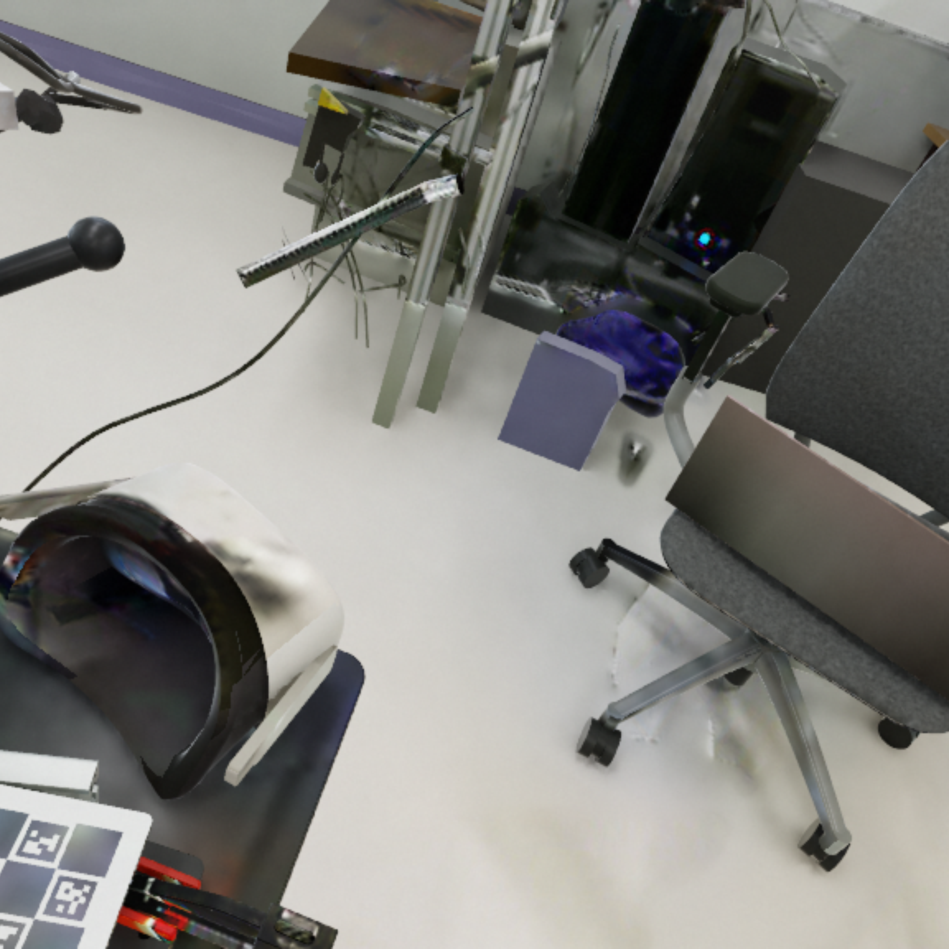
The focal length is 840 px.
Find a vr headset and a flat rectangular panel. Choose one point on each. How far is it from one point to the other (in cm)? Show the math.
Vr headset: pixel (193, 570), depth ≈ 43.8 cm
Flat rectangular panel: pixel (836, 539), depth ≈ 115.8 cm
Gap across the image ≈ 64.4 cm
Depth gap = 115.8 − 43.8 = 72.0 cm
Straight-line distance = √(gap across the image² + depth gap²) = √(64.4² + 72.0²) = 96.6 cm
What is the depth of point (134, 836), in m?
0.369
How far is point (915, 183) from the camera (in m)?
1.297
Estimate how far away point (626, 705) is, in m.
1.389
